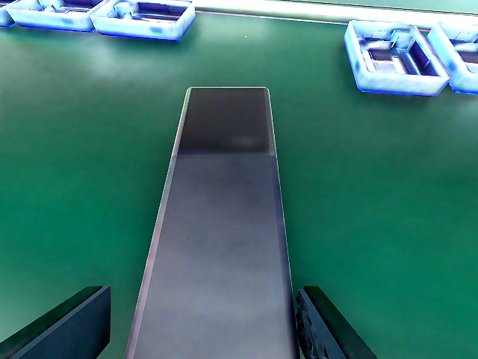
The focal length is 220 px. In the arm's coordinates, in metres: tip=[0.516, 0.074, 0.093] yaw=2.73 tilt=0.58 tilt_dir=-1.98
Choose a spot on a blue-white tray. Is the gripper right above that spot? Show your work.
Blue-white tray: at (403, 49)
Spot straight below the gripper: (212, 317)
Offset right in the picture ≈ 0.201 m
Offset up in the picture ≈ 0.258 m
Picture right, in the arm's axes = (cos(yaw), sin(yaw)) = (cos(2.73), sin(2.73)) = (-0.916, 0.400)
Picture up, in the arm's axes = (-sin(yaw), cos(yaw)) = (-0.400, -0.916)
Move = offset right × picture right + offset up × picture up = 0.201 × (-0.916, 0.400) + 0.258 × (-0.400, -0.916) = (-0.287, -0.156) m
Target = tip + move = (0.516, 0.074) + (-0.287, -0.156) = (0.229, -0.082) m
Length of the move = √((-0.287)² + (-0.156)²) = 0.327 m
Lined up (within 0.02 m)? 0.327 ≥ 0.02, so no
